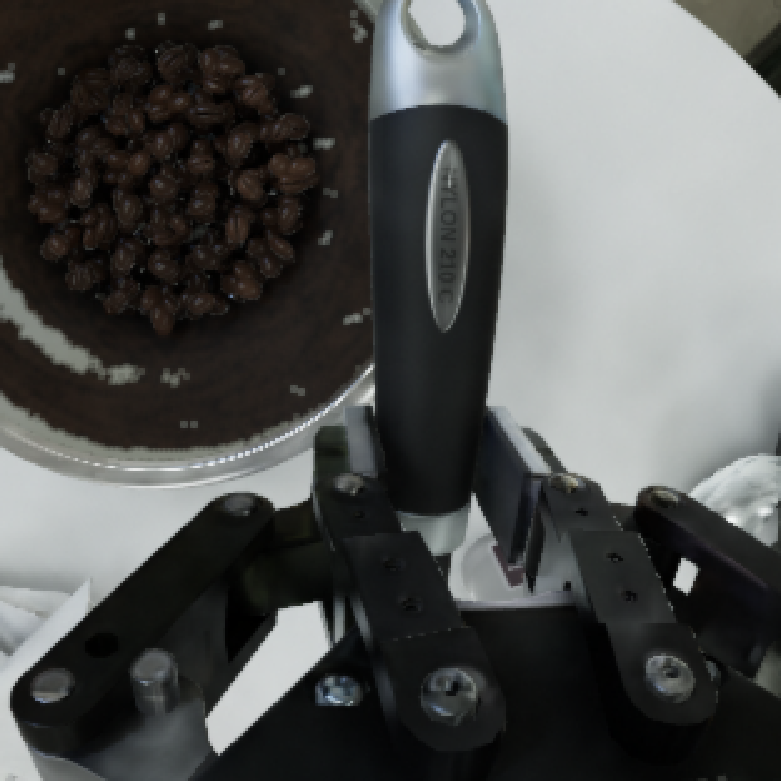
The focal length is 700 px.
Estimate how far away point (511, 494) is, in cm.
13.7
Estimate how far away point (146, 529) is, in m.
0.343
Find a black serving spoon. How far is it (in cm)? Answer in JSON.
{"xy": [434, 111], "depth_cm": 12.2}
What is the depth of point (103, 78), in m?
0.229
